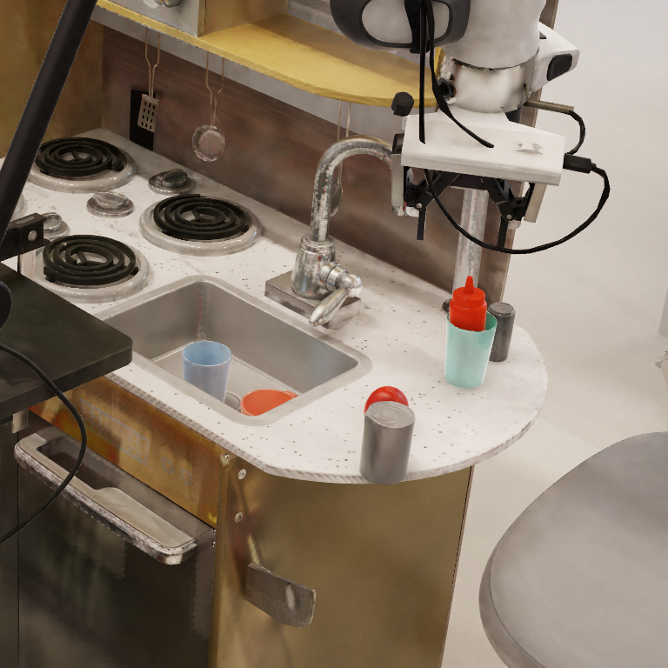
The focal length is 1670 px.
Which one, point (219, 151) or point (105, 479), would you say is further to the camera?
point (219, 151)

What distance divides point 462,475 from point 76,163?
573 millimetres

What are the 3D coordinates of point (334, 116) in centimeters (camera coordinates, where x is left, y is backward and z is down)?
(0.0, -177.4, -23.1)

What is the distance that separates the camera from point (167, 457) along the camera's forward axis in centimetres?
155.7

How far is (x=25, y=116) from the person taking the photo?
951mm

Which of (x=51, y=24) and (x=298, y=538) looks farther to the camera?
(x=51, y=24)

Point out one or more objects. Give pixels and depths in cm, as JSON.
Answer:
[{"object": "hanging slotted spatula", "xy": [156, 103], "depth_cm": 190.8}, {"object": "hanging round utensil", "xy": [206, 149], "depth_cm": 187.4}, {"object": "faucet", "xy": [380, 145], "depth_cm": 162.4}, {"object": "tap lever", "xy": [340, 287], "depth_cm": 167.4}, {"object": "larger gray cylinder", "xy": [390, 444], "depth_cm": 143.2}, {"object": "teal cup", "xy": [461, 349], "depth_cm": 158.3}]

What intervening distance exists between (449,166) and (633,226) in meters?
2.007

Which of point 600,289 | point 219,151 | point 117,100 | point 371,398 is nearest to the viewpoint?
point 371,398

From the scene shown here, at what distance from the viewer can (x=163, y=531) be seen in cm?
158.0

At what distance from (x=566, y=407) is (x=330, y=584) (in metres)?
1.052

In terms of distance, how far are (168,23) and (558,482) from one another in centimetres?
60.7

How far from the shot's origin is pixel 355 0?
1.299 metres

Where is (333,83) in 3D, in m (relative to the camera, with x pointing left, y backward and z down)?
(0.000, -1.600, -0.240)

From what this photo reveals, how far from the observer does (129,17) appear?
1.736 m

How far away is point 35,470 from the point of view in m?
1.660

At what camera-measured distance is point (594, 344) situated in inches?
112.89

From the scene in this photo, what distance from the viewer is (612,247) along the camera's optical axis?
10.532 feet
